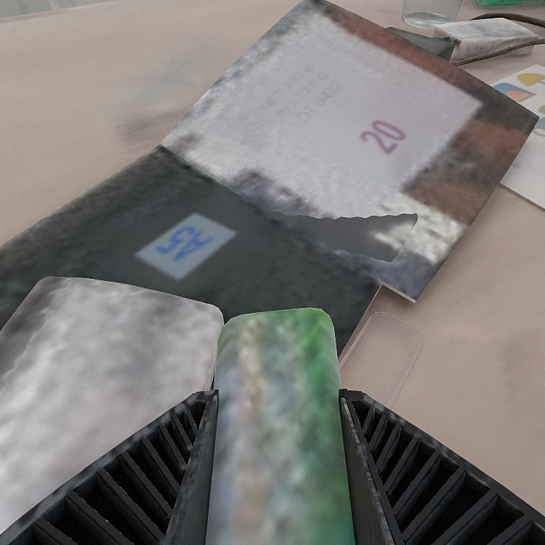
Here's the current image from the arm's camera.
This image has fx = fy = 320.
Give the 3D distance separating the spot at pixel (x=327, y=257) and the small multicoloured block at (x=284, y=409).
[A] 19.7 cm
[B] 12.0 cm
B
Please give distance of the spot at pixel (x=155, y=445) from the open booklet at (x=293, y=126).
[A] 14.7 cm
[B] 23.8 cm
B
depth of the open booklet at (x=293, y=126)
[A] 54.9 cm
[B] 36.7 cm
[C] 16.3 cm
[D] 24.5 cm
D
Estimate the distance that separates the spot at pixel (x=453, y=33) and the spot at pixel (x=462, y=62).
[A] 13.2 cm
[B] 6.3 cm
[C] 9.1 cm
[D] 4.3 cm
D
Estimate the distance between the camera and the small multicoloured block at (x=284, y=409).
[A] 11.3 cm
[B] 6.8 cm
B
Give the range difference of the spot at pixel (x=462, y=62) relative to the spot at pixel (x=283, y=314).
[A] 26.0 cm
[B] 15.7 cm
A
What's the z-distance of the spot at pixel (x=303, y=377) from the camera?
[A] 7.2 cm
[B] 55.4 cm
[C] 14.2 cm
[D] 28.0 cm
A
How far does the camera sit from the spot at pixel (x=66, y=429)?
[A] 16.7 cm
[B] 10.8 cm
B
